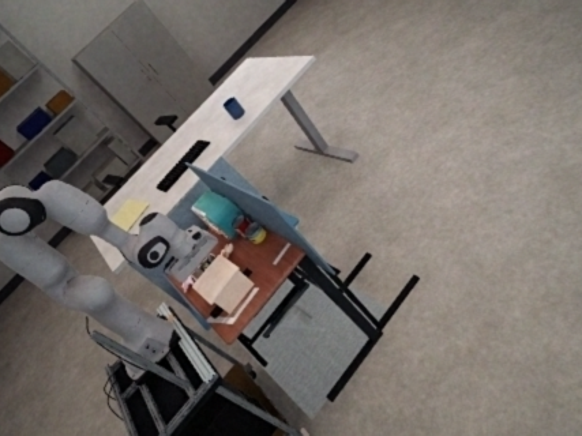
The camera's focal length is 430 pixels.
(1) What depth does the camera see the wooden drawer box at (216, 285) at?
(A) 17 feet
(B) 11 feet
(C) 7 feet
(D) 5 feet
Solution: (D) 5 feet
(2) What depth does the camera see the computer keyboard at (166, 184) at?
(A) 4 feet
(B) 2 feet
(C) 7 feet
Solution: (C) 7 feet
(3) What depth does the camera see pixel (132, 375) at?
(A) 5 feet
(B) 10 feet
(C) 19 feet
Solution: (A) 5 feet
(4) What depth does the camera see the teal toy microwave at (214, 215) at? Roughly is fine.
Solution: 5 feet
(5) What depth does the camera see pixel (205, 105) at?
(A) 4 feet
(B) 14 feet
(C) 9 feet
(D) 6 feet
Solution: (C) 9 feet
